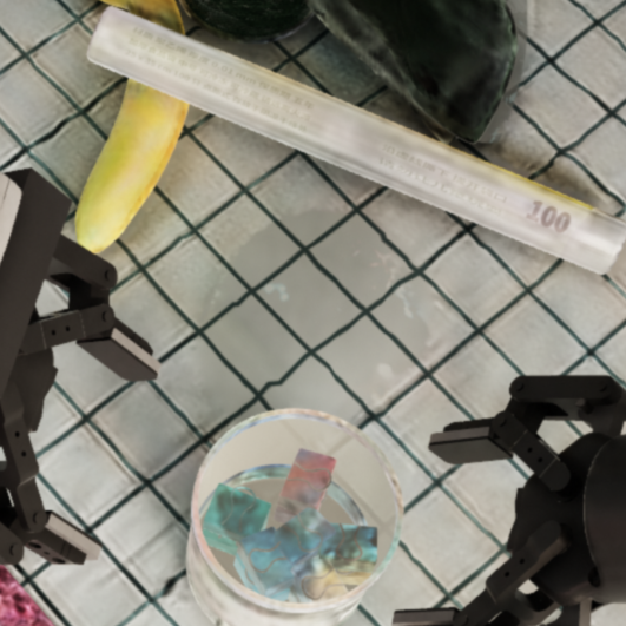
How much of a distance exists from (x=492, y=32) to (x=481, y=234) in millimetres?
117

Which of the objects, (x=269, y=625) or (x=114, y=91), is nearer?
(x=269, y=625)

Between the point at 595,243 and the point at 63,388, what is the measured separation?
0.966ft

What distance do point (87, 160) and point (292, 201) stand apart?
11.5 centimetres

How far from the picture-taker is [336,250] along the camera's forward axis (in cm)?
111.0

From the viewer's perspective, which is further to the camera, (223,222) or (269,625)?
(223,222)

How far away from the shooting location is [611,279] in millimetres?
1120

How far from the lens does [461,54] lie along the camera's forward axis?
113.6 centimetres

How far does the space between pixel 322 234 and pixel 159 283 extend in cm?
9.4

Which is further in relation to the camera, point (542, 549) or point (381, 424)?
point (381, 424)

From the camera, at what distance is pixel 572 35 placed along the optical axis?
118.6 centimetres

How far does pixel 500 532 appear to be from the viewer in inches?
41.35

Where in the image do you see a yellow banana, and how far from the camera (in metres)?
(99, 224), 1.072 metres

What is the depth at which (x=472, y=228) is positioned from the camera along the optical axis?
1125mm

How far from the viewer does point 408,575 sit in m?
1.035

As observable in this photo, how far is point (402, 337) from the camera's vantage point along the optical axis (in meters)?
1.092

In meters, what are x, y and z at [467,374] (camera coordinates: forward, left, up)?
(1.087, -0.082, -0.033)

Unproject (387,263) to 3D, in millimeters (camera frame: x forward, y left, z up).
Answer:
(1110, -40, 27)
